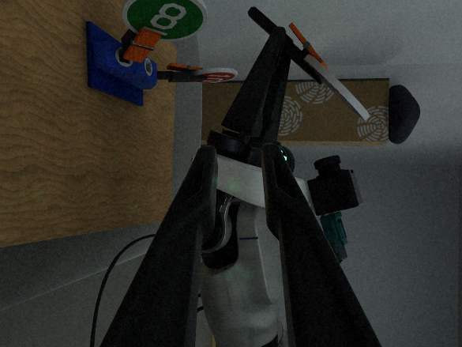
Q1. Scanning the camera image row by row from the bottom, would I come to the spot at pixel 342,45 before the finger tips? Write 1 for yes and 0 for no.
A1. 0

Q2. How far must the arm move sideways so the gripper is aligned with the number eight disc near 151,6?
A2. 2.4 inches left

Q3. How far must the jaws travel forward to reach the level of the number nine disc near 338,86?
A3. roughly 4.0 inches

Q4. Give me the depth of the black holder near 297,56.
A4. roughly 8.8 inches

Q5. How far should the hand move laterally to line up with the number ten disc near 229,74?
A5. 0.6 inches left

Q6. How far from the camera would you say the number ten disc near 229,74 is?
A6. roughly 15.1 inches

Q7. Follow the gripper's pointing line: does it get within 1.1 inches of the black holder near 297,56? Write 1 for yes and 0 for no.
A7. 0

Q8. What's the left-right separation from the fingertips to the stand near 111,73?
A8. 4.9 inches left

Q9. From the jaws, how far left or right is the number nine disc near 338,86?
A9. 2.4 inches right

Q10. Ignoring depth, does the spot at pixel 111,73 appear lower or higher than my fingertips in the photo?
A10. higher

